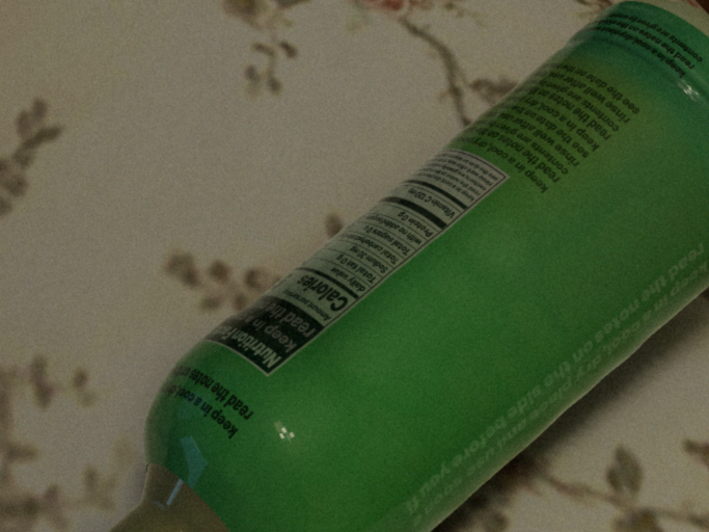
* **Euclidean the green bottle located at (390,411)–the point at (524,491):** 65 mm
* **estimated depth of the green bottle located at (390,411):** 590 mm
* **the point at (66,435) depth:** 651 mm
